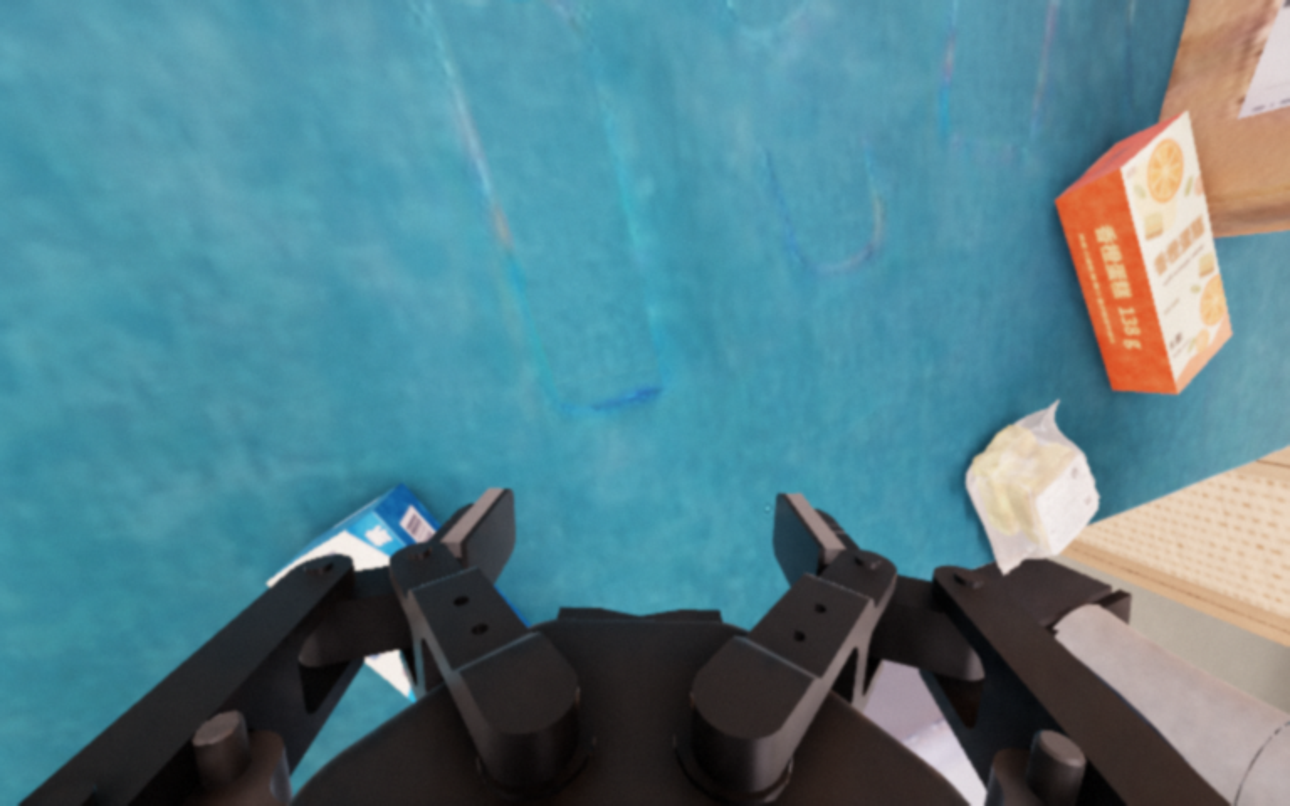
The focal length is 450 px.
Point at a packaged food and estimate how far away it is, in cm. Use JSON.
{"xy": [1018, 514], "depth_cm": 38.2}
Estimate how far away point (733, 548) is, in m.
0.345
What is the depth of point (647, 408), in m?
0.305
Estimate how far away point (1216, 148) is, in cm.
37.6
